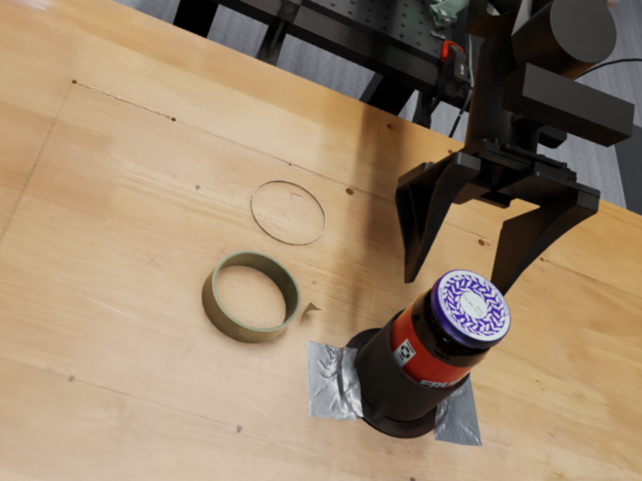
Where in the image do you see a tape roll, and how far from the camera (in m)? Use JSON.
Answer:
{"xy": [208, 294], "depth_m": 0.651}

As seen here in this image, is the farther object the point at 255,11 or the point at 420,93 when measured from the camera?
the point at 420,93

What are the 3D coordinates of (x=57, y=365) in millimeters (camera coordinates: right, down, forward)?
(-199, 94, 576)

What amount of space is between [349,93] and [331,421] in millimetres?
1794

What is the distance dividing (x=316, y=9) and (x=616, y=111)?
0.55m

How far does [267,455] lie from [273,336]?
0.10 metres

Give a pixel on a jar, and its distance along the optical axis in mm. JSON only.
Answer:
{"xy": [448, 362], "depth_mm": 593}

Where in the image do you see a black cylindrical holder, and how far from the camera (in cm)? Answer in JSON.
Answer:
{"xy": [397, 407], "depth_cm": 64.7}

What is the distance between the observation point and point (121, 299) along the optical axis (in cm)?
63.0

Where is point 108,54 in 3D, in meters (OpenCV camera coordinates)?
(-0.220, -0.193, 0.789)

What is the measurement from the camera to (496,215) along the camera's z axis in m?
0.88

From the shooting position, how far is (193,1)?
1.45 meters

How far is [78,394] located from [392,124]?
49.7 centimetres

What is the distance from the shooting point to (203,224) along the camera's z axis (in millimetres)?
709

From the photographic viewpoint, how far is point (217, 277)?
2.233 ft

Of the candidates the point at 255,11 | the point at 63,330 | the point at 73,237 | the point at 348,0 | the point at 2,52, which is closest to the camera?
the point at 63,330

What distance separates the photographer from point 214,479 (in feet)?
1.88

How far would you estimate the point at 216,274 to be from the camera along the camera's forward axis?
65.6 cm

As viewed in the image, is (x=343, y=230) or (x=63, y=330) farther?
(x=343, y=230)

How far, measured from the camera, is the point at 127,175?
0.71 m
